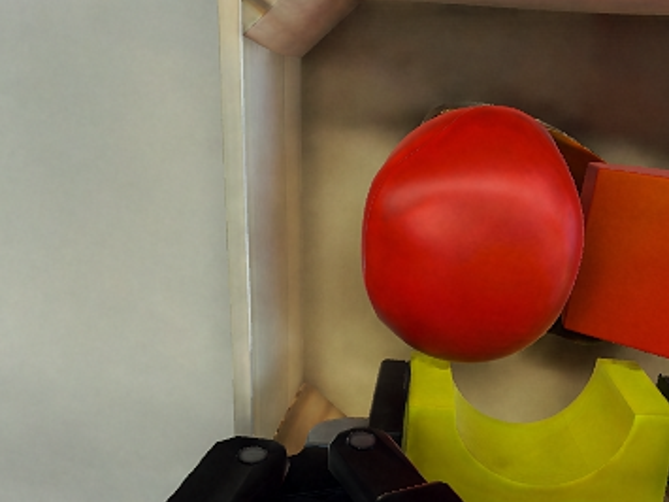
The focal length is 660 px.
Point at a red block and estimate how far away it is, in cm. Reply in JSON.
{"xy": [664, 285], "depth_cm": 14.9}
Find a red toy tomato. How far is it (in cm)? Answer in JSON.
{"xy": [434, 246], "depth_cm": 13.6}
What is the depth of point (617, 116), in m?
0.182
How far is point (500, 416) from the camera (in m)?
0.212
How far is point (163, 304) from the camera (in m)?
0.206
